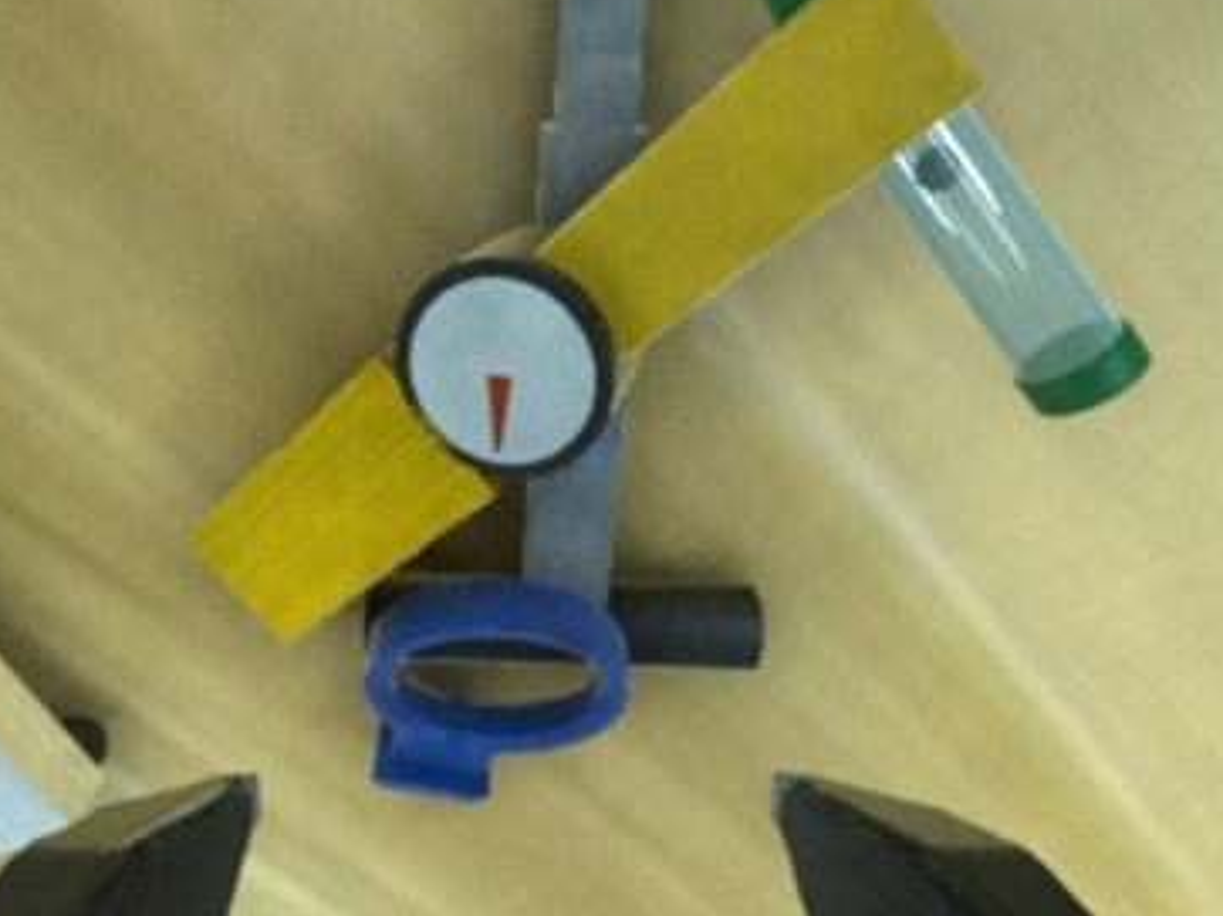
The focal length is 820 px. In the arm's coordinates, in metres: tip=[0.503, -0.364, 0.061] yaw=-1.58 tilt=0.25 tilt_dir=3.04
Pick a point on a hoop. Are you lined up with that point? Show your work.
Hoop: pixel (434, 735)
Where the gripper would land: (517, 552)
Offset right in the picture: about -0.013 m
Offset up in the picture: about -0.023 m
Picture right, in the arm's axes = (cos(yaw), sin(yaw)) = (cos(-1.58), sin(-1.58)) = (-0.009, -1.000)
Picture up, in the arm's axes = (-sin(yaw), cos(yaw)) = (1.000, -0.009)
Move = offset right * picture right + offset up * picture up = -0.013 * (-0.009, -1.000) + (-0.023) * (1.000, -0.009) = (-0.023, 0.013) m
Target = tip + move = (0.503, -0.364) + (-0.023, 0.013) = (0.480, -0.351) m
Length of the move = sqrt((-0.023)^2 + 0.013^2) = 0.026 m
Lined up (within 0.02 m)? 0.026 >= 0.02, so no
